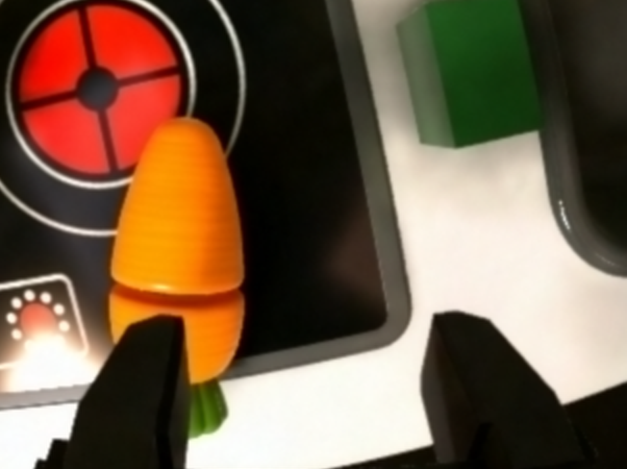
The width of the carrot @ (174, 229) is 3cm.
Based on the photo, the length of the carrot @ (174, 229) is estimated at 5cm.
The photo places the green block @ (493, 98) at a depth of 15cm.
